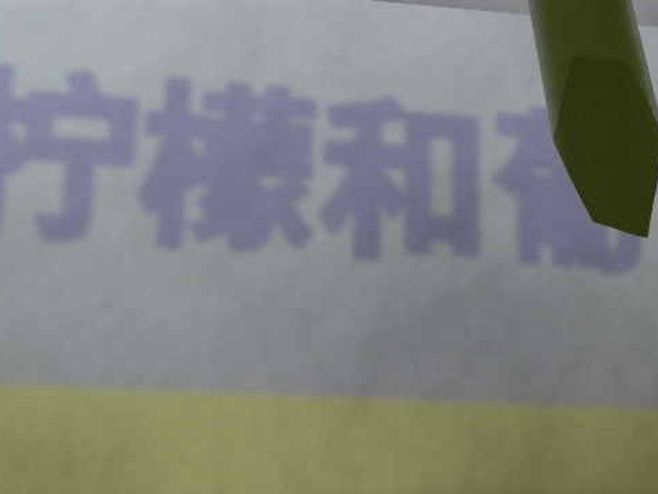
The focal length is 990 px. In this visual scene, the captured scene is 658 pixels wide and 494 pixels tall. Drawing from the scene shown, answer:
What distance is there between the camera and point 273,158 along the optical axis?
0.362 feet

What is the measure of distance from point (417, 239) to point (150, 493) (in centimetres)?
4.0

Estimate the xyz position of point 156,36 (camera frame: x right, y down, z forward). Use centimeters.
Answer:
(-1.9, -2.4, 11.0)

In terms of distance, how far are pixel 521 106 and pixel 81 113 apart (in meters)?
0.050

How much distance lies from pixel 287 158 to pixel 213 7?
0.019 metres

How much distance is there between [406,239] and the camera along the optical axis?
11.1cm

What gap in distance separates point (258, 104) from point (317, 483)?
1.65 inches

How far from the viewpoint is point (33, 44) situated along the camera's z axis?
10.8 centimetres

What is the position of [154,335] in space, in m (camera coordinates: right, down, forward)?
(-0.019, 0.009, 0.104)

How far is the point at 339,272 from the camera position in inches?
4.30

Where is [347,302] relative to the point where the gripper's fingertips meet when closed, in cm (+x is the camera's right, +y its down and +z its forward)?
(0.3, -0.1, 0.8)

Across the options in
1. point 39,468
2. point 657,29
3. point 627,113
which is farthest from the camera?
point 657,29

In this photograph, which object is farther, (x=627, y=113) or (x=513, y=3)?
(x=513, y=3)

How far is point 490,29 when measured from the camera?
0.118 metres

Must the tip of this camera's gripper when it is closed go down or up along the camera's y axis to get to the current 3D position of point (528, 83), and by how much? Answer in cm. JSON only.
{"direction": "up", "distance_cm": 2.6}

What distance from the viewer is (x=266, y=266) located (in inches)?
4.25

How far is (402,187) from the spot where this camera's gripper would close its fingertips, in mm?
20

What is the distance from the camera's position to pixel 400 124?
11.4 centimetres

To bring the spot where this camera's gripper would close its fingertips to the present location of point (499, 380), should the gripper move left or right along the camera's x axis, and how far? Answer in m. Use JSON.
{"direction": "right", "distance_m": 0.020}

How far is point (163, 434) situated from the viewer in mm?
103

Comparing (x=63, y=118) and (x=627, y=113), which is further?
(x=63, y=118)

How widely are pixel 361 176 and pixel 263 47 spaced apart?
0.018 meters

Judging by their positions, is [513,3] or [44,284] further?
[513,3]

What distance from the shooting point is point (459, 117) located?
11.5 cm

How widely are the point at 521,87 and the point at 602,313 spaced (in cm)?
2.8

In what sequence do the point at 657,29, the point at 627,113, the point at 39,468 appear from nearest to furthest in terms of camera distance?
the point at 627,113 < the point at 39,468 < the point at 657,29

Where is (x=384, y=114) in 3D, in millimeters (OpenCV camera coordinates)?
(6, -15, 114)
